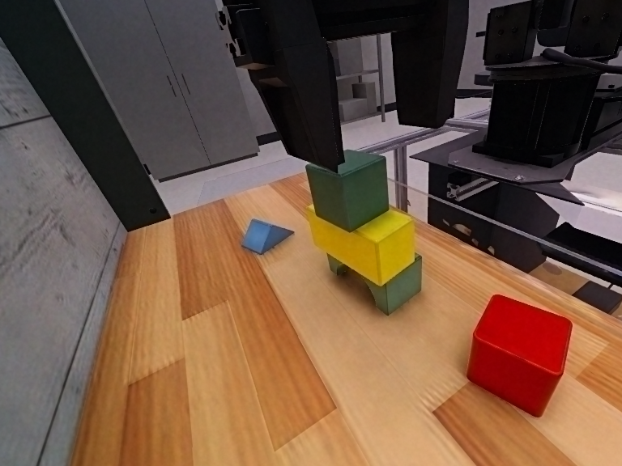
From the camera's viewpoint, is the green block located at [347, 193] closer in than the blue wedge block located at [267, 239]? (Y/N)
Y
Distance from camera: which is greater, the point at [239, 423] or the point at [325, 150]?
the point at [239, 423]
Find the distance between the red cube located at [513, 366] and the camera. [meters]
0.094 m
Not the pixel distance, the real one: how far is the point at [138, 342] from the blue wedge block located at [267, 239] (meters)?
0.107 m
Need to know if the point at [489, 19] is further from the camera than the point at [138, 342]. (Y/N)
Y
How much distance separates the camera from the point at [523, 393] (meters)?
0.096 m
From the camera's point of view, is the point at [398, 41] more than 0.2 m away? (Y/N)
N
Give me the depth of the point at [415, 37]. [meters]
0.108 m
